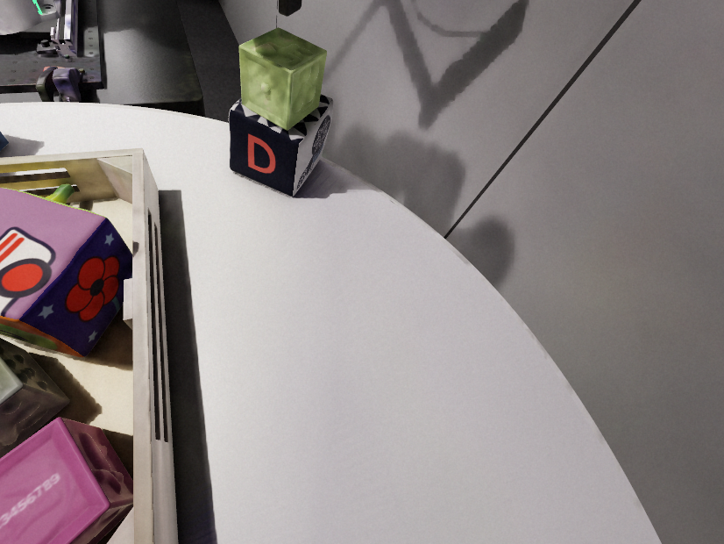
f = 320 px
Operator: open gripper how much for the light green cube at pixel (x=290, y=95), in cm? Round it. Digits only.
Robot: 8
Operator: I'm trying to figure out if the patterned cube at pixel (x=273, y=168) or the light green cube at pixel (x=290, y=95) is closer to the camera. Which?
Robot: light green cube
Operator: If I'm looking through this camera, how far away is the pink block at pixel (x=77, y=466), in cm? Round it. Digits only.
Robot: 16
